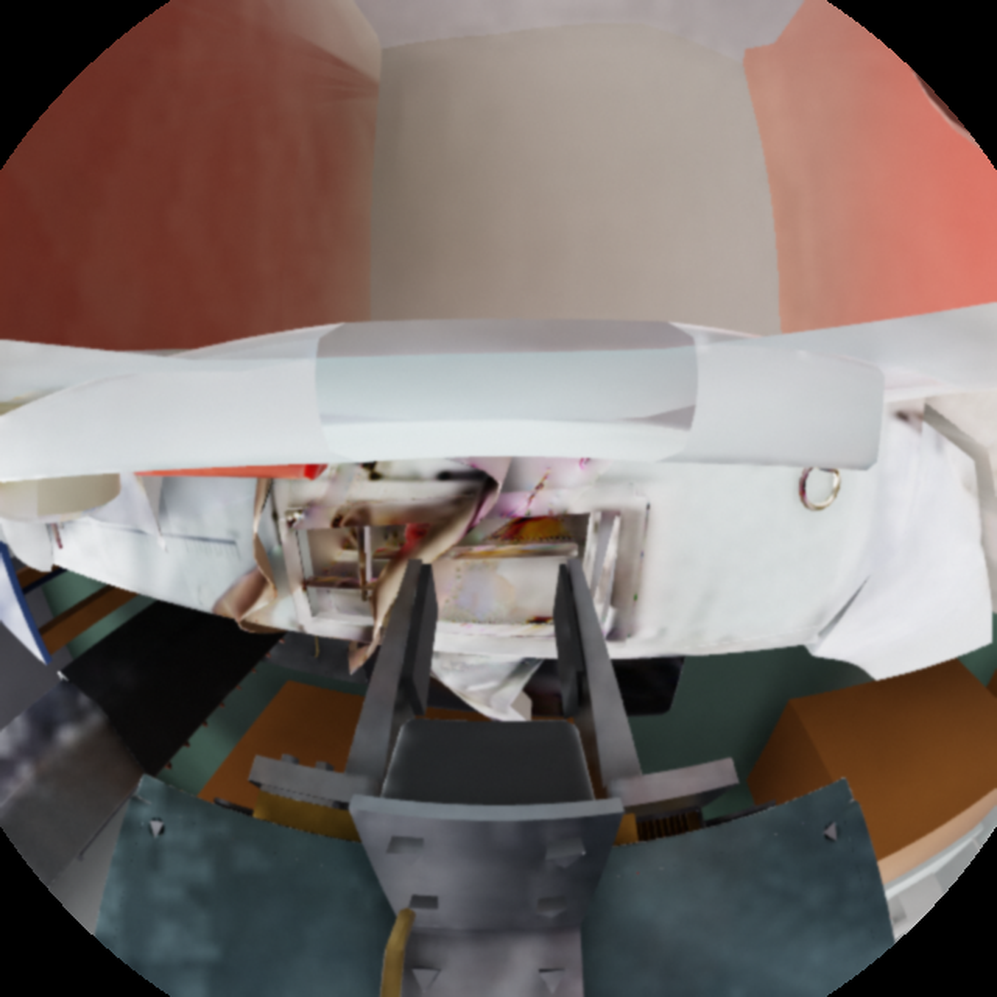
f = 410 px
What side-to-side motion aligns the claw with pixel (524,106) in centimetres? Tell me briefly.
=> For pixel (524,106): 0.9 cm to the right.
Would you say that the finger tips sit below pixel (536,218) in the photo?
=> Yes.
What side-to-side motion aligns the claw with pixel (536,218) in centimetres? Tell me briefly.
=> For pixel (536,218): 1.2 cm to the right.
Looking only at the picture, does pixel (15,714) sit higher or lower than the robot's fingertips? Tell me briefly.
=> In the picture, pixel (15,714) appears lower than the robot's fingertips.
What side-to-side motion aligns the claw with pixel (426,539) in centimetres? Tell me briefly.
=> For pixel (426,539): 3.1 cm to the left.
